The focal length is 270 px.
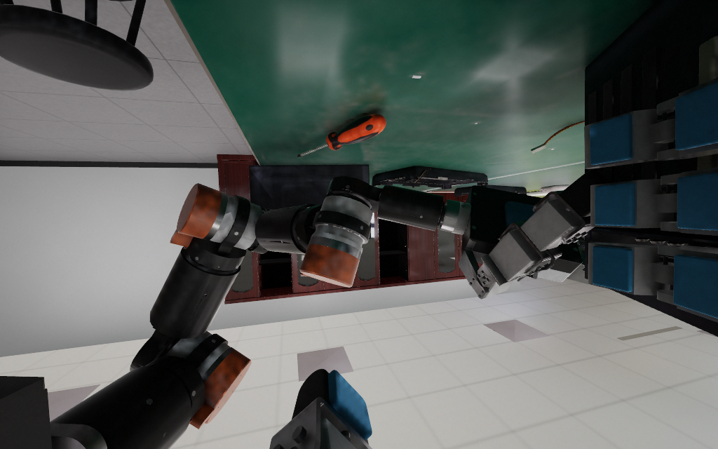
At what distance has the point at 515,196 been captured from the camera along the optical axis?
350 millimetres

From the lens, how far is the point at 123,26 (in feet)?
4.025

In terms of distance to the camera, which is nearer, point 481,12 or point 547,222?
point 481,12

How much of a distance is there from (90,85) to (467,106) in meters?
1.092

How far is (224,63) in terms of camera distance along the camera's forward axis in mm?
208

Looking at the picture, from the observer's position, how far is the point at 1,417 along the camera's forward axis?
0.665 ft

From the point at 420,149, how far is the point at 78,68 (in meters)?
0.927

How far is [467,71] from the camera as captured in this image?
233 mm

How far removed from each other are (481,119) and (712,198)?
0.935ft

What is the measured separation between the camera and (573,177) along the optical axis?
3.588 ft

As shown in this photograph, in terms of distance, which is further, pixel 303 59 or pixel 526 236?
pixel 526 236

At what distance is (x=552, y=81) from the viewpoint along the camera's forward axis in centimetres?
25.6

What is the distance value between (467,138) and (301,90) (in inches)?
11.92

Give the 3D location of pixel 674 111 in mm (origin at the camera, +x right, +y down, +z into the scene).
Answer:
(143, -51, 124)

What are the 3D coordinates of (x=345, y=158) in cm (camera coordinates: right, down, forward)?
(-2.9, -14.0, 57.5)

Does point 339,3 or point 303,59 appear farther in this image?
point 303,59

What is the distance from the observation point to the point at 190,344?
1.679 ft
